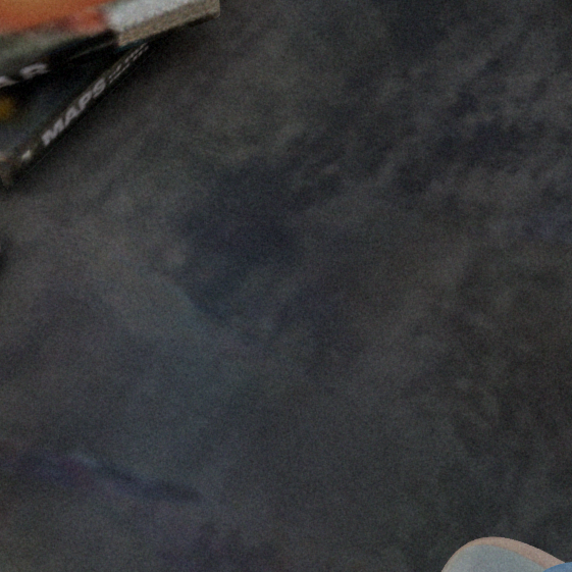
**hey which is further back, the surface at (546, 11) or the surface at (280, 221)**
The surface at (546, 11) is more distant.

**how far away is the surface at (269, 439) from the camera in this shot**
Roughly 38.3 centimeters.

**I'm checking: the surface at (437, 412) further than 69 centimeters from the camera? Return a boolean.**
False

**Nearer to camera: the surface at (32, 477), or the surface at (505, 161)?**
The surface at (32, 477), it seems.

